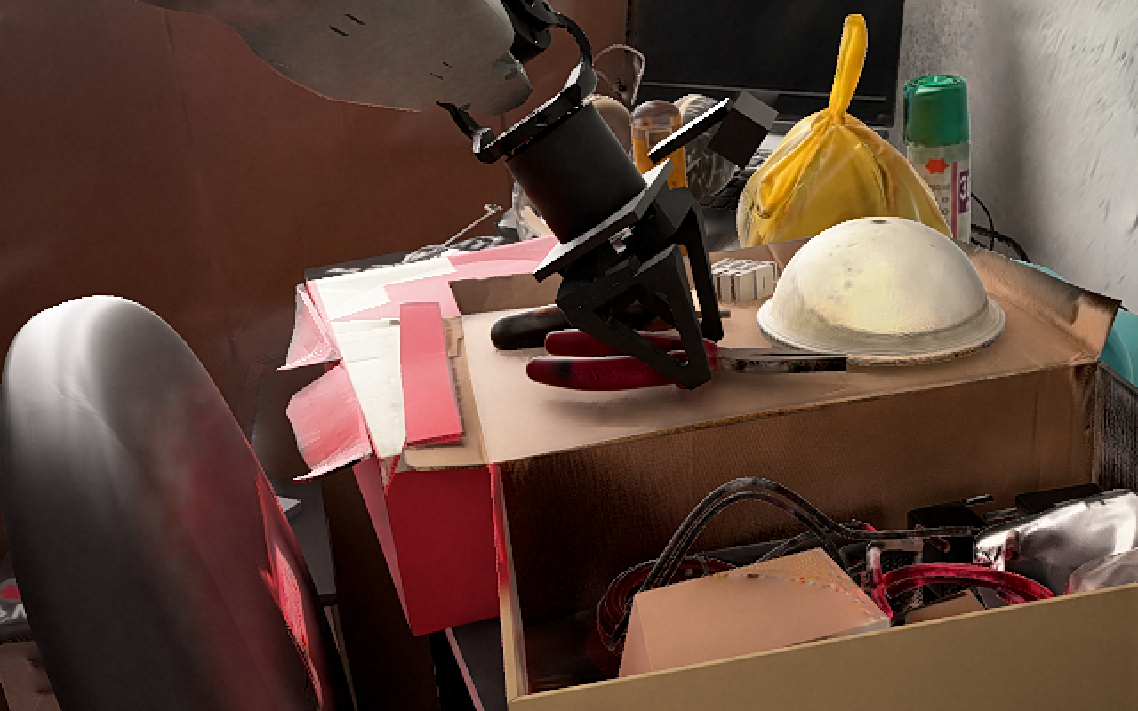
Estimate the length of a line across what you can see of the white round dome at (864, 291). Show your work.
Actual span ≈ 11.8 cm
Endpoints: (775, 291), (984, 291)
Span in pixels = 984 − 775 = 209 px
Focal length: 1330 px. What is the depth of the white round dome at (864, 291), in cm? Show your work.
Distance from the camera = focal length × actual span / span in pixels = 1330 × 11.8 / 209 = 75.1 cm
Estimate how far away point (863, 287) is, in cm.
74.2
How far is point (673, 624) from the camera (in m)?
0.585
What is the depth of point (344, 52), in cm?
58.3
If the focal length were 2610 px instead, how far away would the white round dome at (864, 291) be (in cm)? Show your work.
Distance from the camera = focal length × actual span / span in pixels = 2610 × 11.8 / 209 = 147.4 cm
